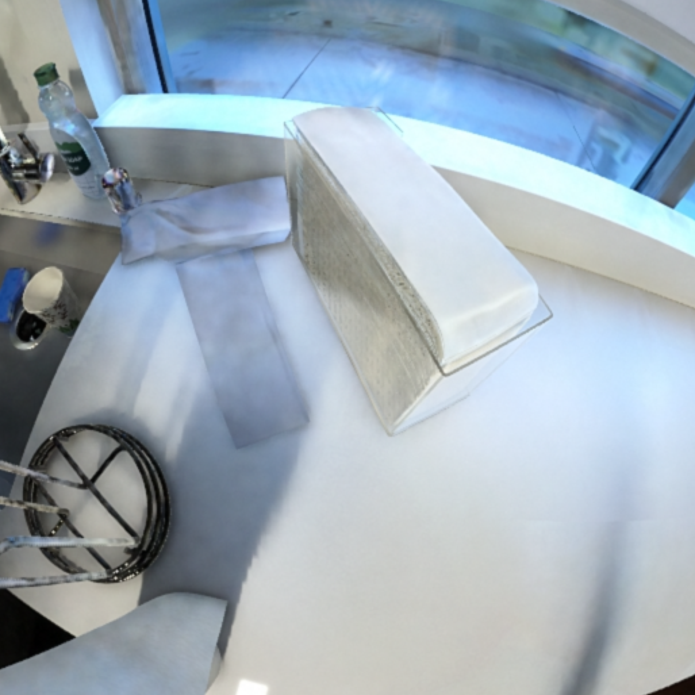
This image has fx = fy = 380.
nearest pick (the black wire paper towel stand @ (27, 505), the clear dish soap bottle @ (60, 99)): black wire paper towel stand
distant one of the flat white paper sheet @ (249, 363), pixel (432, 240): flat white paper sheet @ (249, 363)
pixel (641, 426) camera depth (cm): 38.9
camera depth of pixel (33, 345) (cm): 53.9
distance the flat white paper sheet @ (249, 363) to the black wire paper towel stand @ (27, 505) (cm): 25.5
dist pixel (432, 240) to pixel (33, 345) (cm): 70.0
